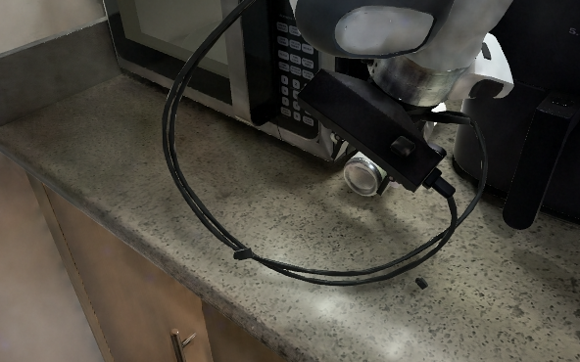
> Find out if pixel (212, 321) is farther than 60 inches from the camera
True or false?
false
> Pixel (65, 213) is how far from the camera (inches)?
34.6 inches
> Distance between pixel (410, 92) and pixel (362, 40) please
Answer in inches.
4.1 inches
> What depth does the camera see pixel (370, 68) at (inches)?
19.1 inches
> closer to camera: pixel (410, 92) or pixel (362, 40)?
pixel (362, 40)
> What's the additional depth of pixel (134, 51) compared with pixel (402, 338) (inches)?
14.5 inches
